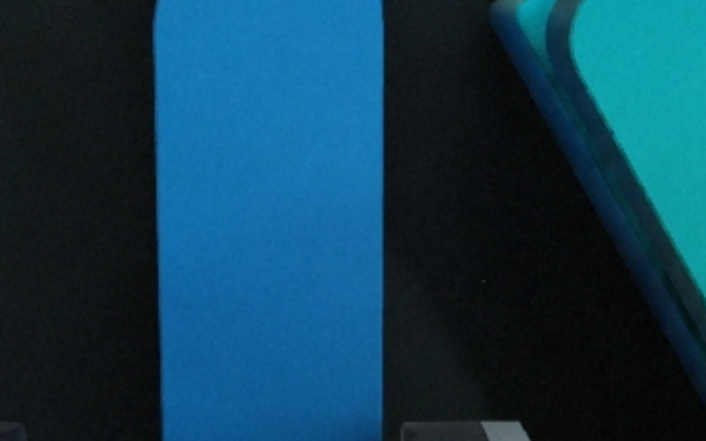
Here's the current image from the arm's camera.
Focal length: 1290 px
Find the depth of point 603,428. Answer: 23.1 cm
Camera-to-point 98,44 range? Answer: 21.9 cm
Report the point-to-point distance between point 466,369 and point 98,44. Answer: 8.6 cm
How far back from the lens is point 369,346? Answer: 16.8 cm
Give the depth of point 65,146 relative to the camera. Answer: 22.1 cm
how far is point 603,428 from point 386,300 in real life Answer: 4.5 cm
